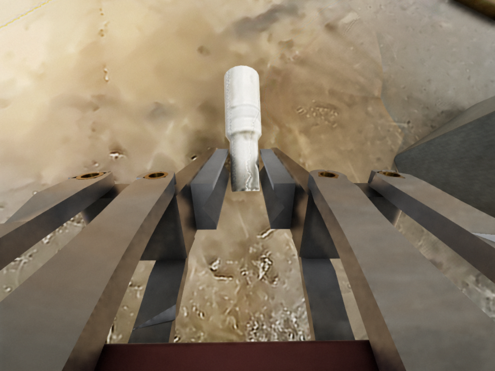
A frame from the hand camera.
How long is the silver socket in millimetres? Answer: 75 millimetres.
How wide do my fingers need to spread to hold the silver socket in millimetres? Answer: 22 millimetres.
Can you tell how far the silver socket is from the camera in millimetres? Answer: 100 millimetres.
